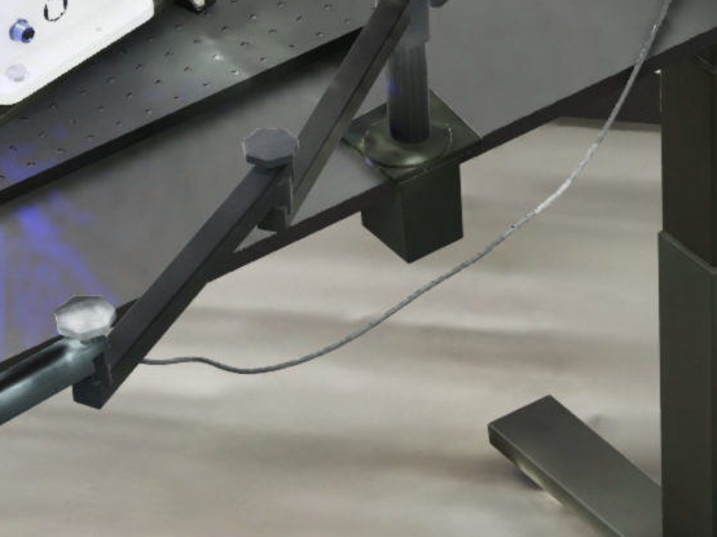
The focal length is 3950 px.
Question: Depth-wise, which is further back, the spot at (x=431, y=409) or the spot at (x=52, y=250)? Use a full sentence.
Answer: Of the spot at (x=431, y=409) and the spot at (x=52, y=250), the camera is farther from the spot at (x=431, y=409).

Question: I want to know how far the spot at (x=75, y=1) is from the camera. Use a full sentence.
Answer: Measured from the camera, the spot at (x=75, y=1) is 2.89 metres away.

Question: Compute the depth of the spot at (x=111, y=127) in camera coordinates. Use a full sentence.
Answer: The z-distance from the camera to the spot at (x=111, y=127) is 2.87 metres.

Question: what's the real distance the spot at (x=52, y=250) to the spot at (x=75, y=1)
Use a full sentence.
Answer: Taking depth into account, the spot at (x=52, y=250) and the spot at (x=75, y=1) are 0.21 metres apart.

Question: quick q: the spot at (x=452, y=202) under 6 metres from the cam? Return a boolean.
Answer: True

